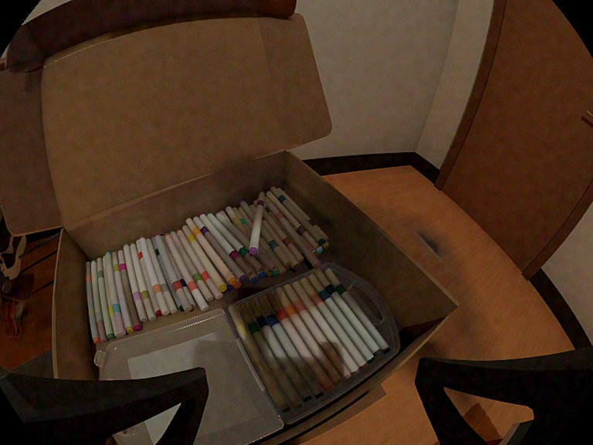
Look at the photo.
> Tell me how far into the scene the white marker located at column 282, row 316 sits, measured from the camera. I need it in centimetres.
The photo places the white marker located at column 282, row 316 at a depth of 23.4cm.
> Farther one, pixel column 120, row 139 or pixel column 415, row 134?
Comparing pixel column 120, row 139 with pixel column 415, row 134, the object at greater depth is pixel column 415, row 134.
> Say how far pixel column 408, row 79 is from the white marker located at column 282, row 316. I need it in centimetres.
Pixel column 408, row 79 and the white marker located at column 282, row 316 are 147.6cm apart.
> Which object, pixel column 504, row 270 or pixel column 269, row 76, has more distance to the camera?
Ranking pixel column 504, row 270 and pixel column 269, row 76 by depth, the farther comes out as pixel column 504, row 270.
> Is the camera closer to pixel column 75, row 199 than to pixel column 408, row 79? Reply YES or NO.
YES
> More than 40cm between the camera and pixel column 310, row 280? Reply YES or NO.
NO
